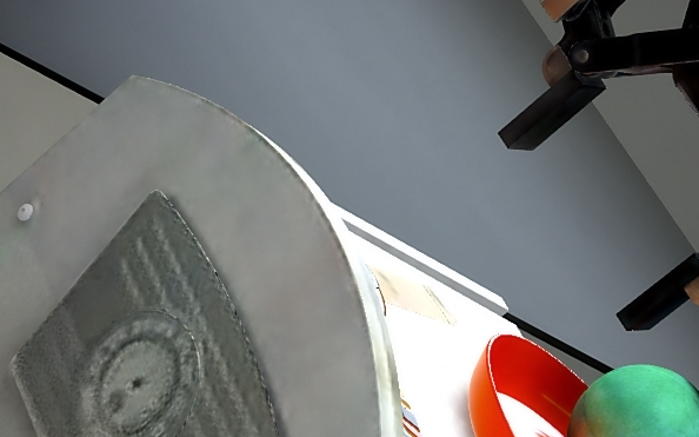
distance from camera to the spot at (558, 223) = 218.5 cm
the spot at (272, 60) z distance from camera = 182.6 cm
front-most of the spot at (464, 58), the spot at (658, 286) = The spot at (658, 286)
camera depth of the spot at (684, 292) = 96.6 cm
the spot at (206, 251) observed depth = 102.7 cm
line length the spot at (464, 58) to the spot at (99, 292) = 129.9 cm
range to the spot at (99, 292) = 104.7 cm
